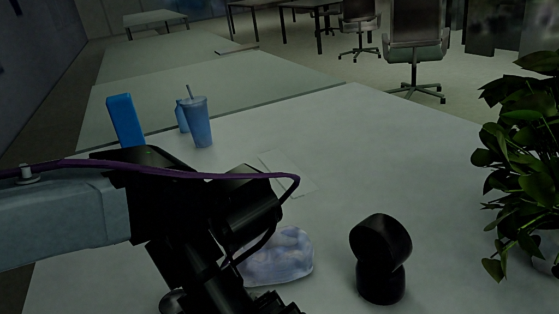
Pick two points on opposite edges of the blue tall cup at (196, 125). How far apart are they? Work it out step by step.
Physical size ≈ 18.2 cm
Edges: (192, 94), (199, 148)
Size in the image = √((199 - 192)² + (148 - 94)²) = 54 px
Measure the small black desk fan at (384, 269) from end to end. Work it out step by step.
Physical size ≈ 14.9 cm
Edges: (376, 213), (389, 305)
Size in the image = √((389 - 376)² + (305 - 213)²) = 93 px
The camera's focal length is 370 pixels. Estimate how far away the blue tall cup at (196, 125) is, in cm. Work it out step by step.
Depth = focal length × physical size / size in the image = 370 × 18.2 / 54 = 124.7 cm
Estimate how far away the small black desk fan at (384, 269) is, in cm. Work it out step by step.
Depth = focal length × physical size / size in the image = 370 × 14.9 / 93 = 59.3 cm
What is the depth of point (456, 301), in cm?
58.8
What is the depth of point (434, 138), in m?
1.100
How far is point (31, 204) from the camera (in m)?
0.237
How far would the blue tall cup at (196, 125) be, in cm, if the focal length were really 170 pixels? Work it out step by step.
Depth = focal length × physical size / size in the image = 170 × 18.2 / 54 = 57.3 cm
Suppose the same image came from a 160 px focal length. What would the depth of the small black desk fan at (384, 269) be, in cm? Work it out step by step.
Depth = focal length × physical size / size in the image = 160 × 14.9 / 93 = 25.6 cm
